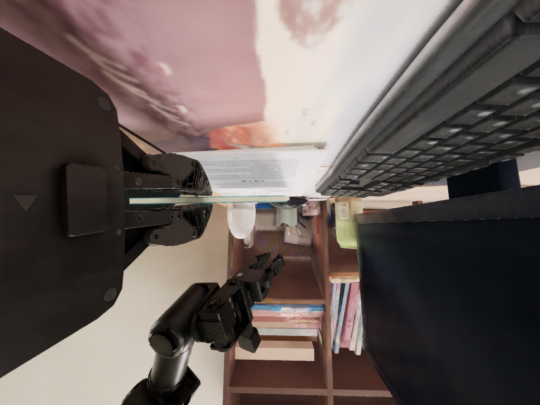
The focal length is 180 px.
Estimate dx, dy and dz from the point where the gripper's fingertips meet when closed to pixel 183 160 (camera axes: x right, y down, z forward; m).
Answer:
(0.005, -0.027, -0.067)

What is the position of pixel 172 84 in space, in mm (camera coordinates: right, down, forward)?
(-63, -76, 118)

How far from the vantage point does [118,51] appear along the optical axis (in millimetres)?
96

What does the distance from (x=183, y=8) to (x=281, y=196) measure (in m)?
0.124

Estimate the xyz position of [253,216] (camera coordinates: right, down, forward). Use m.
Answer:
(-0.050, 0.043, 0.568)

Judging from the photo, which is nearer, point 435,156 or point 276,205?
point 435,156

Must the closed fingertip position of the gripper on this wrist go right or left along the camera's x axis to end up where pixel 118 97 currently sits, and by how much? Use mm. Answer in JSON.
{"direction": "left", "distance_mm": 41}

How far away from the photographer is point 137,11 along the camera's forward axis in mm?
78

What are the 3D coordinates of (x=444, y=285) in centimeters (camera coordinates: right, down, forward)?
(22.3, 10.6, 23.5)

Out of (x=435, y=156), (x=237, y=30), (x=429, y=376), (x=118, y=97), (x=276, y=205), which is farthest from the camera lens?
(x=276, y=205)

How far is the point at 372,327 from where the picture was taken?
1.423 feet

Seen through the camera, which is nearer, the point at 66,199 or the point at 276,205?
the point at 66,199

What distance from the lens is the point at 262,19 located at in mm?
81

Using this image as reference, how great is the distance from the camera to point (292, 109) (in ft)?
0.470

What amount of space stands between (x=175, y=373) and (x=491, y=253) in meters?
0.569

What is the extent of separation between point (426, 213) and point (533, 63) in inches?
8.75

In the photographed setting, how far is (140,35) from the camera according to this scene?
3.46 inches

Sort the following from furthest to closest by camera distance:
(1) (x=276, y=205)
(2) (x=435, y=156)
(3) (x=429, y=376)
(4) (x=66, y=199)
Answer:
(1) (x=276, y=205)
(3) (x=429, y=376)
(2) (x=435, y=156)
(4) (x=66, y=199)

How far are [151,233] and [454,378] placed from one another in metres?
0.373

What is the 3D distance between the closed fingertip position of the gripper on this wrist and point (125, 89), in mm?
109

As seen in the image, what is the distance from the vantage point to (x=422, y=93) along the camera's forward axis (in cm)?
10.6

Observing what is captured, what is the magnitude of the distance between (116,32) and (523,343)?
0.361 meters

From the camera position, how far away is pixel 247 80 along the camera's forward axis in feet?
0.376

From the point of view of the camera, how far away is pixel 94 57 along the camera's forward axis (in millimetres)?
99

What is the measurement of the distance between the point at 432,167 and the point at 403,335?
298mm

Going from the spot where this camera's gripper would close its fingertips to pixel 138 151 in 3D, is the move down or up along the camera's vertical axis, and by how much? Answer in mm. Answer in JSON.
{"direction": "up", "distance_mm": 24}
